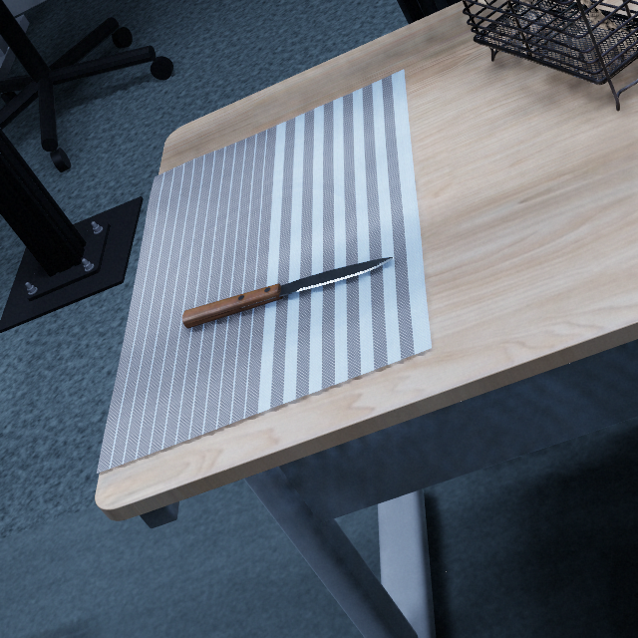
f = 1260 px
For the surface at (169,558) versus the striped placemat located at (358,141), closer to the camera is the striped placemat located at (358,141).
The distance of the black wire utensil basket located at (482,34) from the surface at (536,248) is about 30 centimetres.
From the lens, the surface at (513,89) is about 118 centimetres away.
